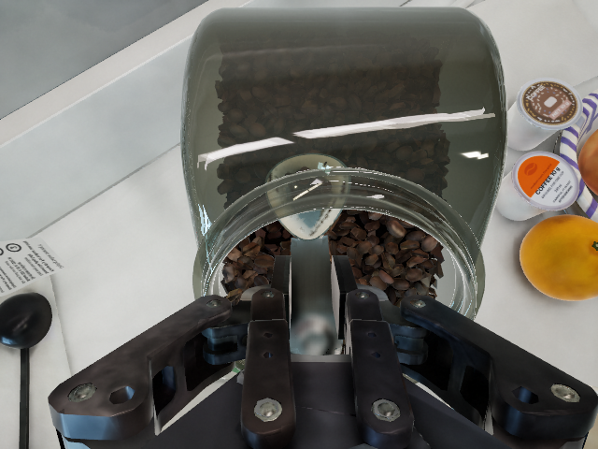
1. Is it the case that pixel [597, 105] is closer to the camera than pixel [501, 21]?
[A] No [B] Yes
[B] Yes
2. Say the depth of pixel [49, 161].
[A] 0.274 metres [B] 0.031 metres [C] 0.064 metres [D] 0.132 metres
[A] 0.274 metres
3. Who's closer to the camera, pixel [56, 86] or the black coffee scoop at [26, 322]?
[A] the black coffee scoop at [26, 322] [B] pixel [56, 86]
[B] pixel [56, 86]
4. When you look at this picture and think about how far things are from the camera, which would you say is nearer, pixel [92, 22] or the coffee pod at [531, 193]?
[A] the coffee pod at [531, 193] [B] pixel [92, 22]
[B] pixel [92, 22]
